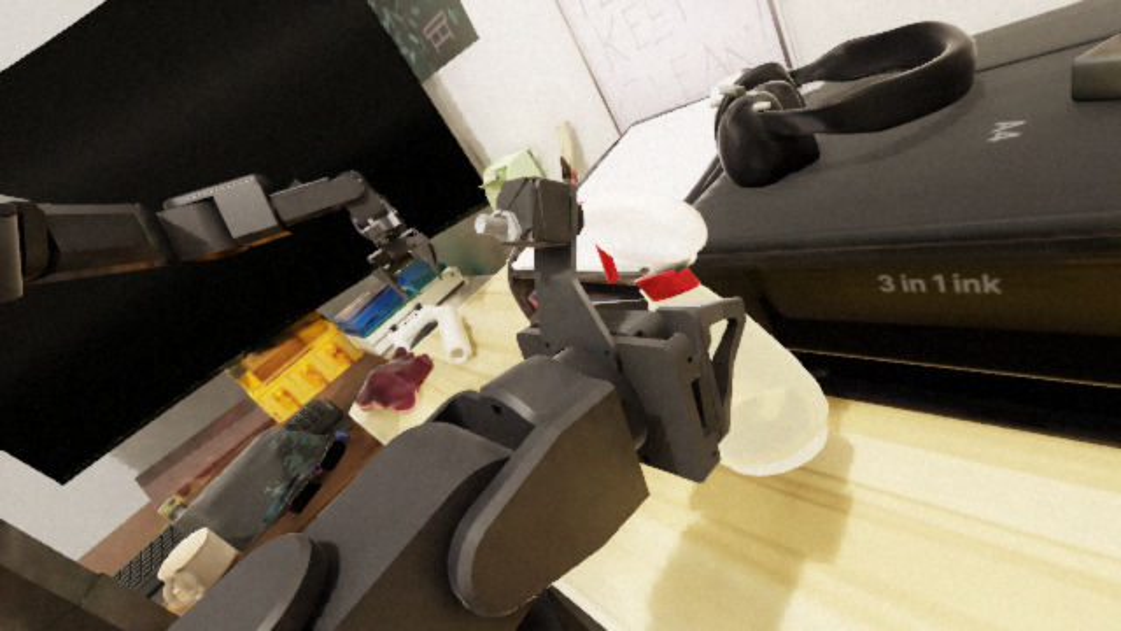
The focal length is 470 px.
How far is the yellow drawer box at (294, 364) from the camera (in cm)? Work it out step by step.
Real size ≈ 17.0 cm
Edges: (272, 338), (317, 392)
Size in pixels = √((317 - 272)² + (392 - 338)²) = 70 px
Depth = focal length · real size / size in pixels = 470 · 17.0 / 70 = 114.1 cm
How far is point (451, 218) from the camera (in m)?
1.077
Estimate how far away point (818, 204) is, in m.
0.337
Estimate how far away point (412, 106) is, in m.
0.950
